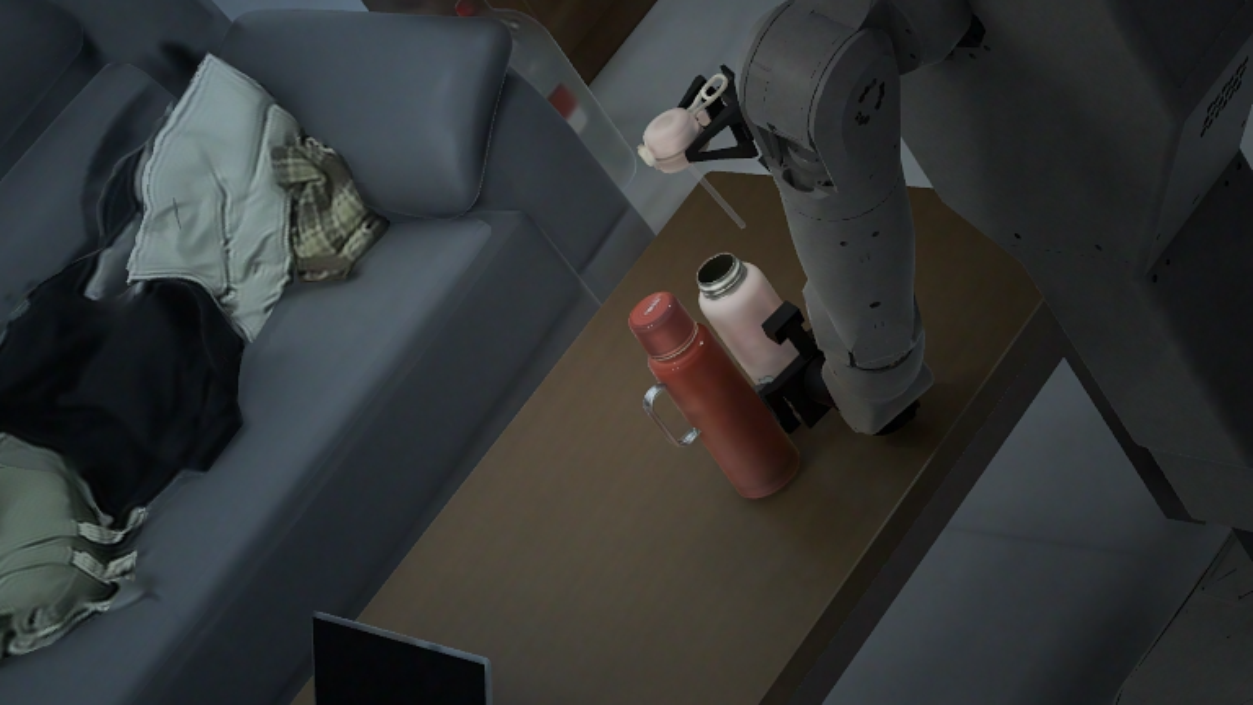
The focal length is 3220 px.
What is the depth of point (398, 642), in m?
3.544
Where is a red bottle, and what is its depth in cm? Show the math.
Pixel: (756, 444)
Edges: (681, 447), (755, 392)
Apparent size = √((755 − 681)² + (447 − 392)²) = 92 px
Real size ≈ 10.4 cm
Depth = focal length × real size ÷ apparent size = 3220 × 10.4 ÷ 92 = 364.0 cm
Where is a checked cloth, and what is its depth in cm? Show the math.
Pixel: (327, 226)
Edges: (325, 145), (347, 276)
Apparent size = √((347 − 325)² + (276 − 145)²) = 133 px
Real size ≈ 19.9 cm
Depth = focal length × real size ÷ apparent size = 3220 × 19.9 ÷ 133 = 481.8 cm
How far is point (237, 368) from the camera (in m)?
4.621
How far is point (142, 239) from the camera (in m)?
4.676
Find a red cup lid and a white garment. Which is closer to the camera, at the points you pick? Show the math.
Red cup lid: pixel (661, 319), depth ≈ 353.7 cm
White garment: pixel (199, 142), depth ≈ 469.6 cm
Depths: 353.7 < 469.6
Closer to the camera: red cup lid
